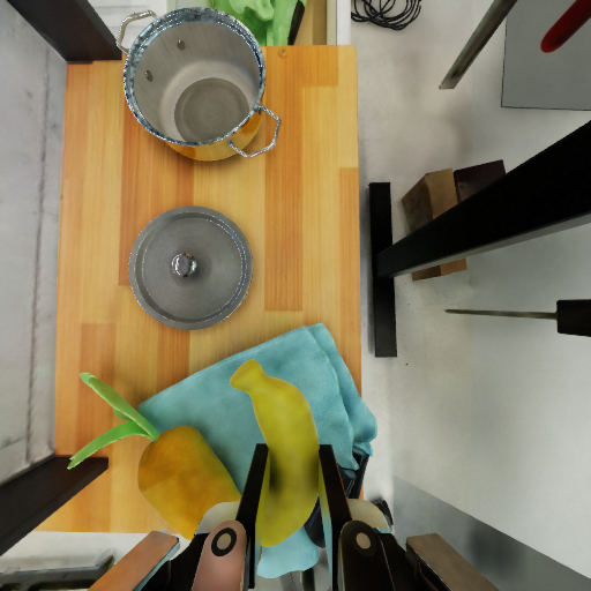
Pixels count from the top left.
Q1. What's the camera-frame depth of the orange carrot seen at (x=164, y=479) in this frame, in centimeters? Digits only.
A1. 11.2

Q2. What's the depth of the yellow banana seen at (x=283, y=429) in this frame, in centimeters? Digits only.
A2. 8.9

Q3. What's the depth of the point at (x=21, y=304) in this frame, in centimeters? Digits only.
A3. 14.5

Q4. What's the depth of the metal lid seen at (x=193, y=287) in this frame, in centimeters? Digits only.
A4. 15.9

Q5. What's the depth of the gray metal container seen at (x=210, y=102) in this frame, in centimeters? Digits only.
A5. 16.8

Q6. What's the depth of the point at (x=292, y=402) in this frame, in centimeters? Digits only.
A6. 9.3

